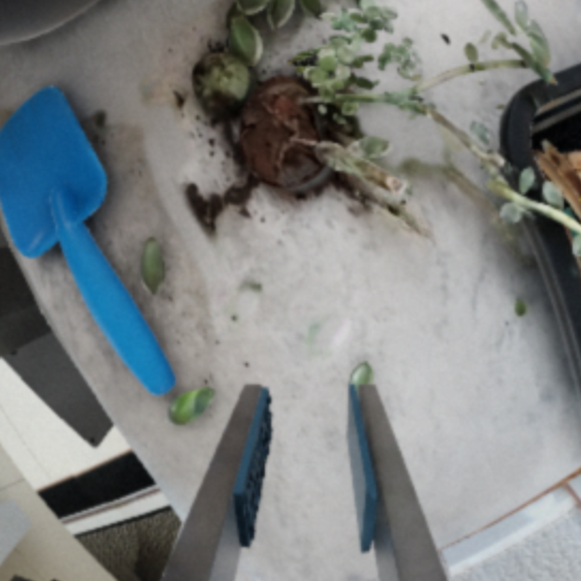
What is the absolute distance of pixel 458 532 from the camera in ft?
0.73

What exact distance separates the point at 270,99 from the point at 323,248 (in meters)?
0.08

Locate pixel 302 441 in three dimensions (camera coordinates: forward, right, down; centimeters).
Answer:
(21.5, 0.6, 8.5)

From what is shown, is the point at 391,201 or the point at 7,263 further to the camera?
the point at 7,263

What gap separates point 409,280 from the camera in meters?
0.20

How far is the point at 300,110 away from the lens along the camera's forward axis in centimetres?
16.3

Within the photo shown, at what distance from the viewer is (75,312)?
211 mm

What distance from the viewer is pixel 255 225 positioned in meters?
0.20

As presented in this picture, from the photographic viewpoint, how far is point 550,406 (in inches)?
7.98

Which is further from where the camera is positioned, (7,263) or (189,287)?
(7,263)

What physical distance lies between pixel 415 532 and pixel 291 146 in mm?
150

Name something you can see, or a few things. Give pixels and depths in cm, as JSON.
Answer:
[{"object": "green succulent cutting", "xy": [216, 84], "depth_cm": 17.7}, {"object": "uprooted succulent", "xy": [276, 154], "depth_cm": 16.6}, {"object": "blue plastic trowel", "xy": [58, 154], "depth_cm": 19.4}]

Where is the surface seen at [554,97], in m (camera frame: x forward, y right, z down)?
(0.121, 0.103, -0.078)

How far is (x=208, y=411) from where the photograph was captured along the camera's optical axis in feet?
0.71

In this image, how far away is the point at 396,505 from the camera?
68mm

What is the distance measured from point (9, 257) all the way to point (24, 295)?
0.10 metres

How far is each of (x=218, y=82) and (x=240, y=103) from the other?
0.02 meters
